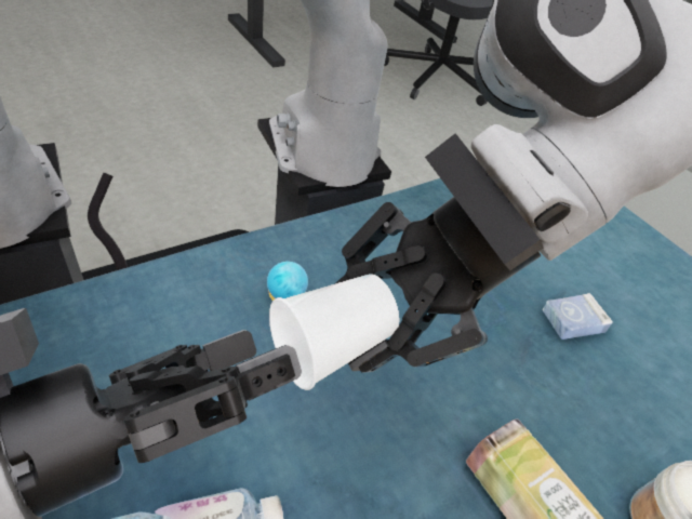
So how far away from us is the yellow tea bottle @ (530, 470) in this picture?
=> The yellow tea bottle @ (530, 470) lies at roughly 49.3 cm from the camera.
how far apart the yellow tea bottle @ (530, 470) and the point at (621, 247)
=> Between the yellow tea bottle @ (530, 470) and the point at (621, 247), the distance is 50.3 cm.
Between the point at (443, 297) and the point at (188, 243), which is further from where the shot was taken?
=> Of the point at (188, 243) and the point at (443, 297), the one farther from the camera is the point at (188, 243).
Give me the depth of the point at (250, 315).
=> The estimated depth of the point at (250, 315) from the camera is 64.7 cm.
Depth reading at the point at (668, 249)?
=> The distance from the camera to the point at (668, 249) is 86.2 cm.
Depth reading at the point at (446, 172)?
=> The camera depth at the point at (446, 172) is 33.6 cm.
